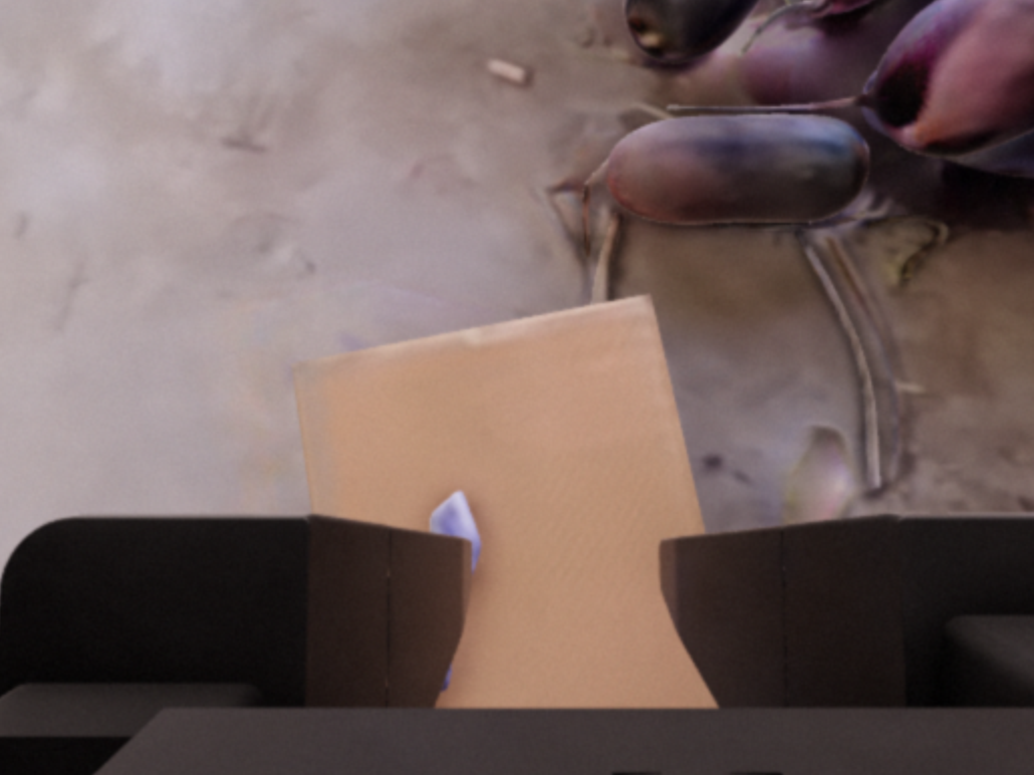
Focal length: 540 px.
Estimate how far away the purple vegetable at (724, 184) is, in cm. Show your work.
Actual size ~ 6.2 cm
Endpoints: (713, 116), (730, 222)
Size in the image = sqrt((730 - 713)**2 + (222 - 116)**2) = 107 px
Depth = focal length * actual size / size in the image = 540 * 6.2 / 107 = 31.3 cm
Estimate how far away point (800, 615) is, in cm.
6.6
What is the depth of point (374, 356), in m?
0.193
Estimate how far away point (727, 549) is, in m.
0.084
